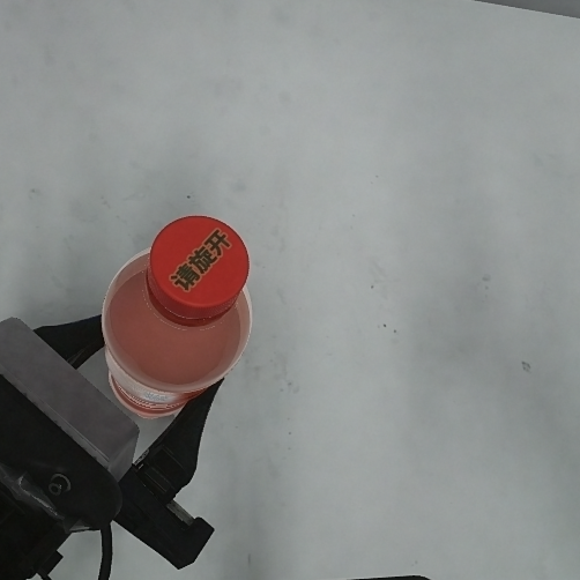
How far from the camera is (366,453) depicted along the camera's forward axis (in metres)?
0.42

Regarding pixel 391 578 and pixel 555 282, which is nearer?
pixel 555 282

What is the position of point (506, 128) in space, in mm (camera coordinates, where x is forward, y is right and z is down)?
(550, 228, -169)

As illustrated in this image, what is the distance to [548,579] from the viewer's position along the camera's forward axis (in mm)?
420

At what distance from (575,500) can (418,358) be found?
17.7 centimetres

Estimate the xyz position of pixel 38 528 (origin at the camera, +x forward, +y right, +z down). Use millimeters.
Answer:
(197, -94, 89)

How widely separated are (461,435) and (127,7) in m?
0.50

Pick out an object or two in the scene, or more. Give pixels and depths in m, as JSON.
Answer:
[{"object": "red bottle cap", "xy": [188, 247], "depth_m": 0.156}]

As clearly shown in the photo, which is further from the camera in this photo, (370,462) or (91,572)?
(370,462)

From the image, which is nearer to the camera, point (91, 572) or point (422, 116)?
point (91, 572)

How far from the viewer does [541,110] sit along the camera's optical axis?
568mm

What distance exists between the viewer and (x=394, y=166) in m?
0.51

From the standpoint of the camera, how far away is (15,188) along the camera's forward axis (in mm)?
425

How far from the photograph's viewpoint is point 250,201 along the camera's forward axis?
465 mm

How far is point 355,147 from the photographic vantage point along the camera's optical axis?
50.4 cm

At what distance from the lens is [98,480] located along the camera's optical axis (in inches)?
6.65

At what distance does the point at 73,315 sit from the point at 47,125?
0.560ft

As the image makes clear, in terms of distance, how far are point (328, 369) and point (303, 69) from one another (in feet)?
0.97
